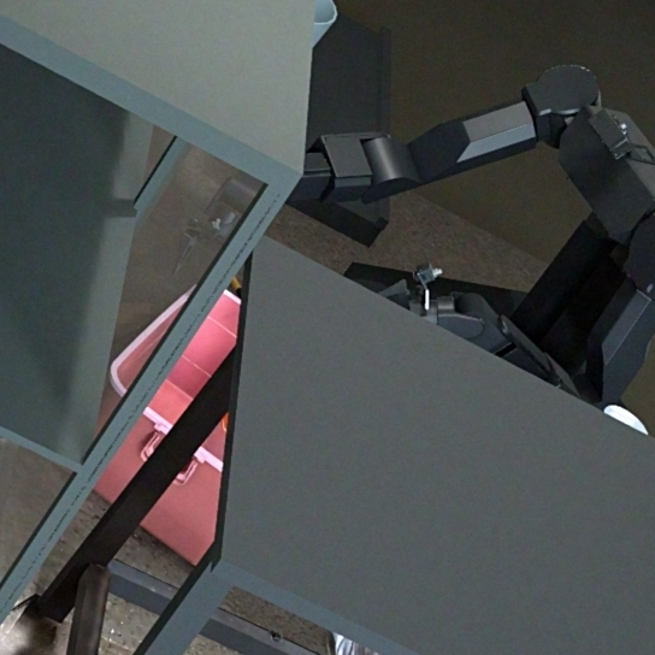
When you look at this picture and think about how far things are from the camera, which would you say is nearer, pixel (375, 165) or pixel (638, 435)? Pixel (638, 435).
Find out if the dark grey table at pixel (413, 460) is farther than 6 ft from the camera Yes.
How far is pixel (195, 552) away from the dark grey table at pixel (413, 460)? 3.1 ft.
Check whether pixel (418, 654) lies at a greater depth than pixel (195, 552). No.
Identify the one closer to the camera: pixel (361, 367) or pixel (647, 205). Pixel (361, 367).
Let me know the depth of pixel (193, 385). 14.2 ft.
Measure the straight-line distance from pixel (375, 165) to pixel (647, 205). 1.7 ft.
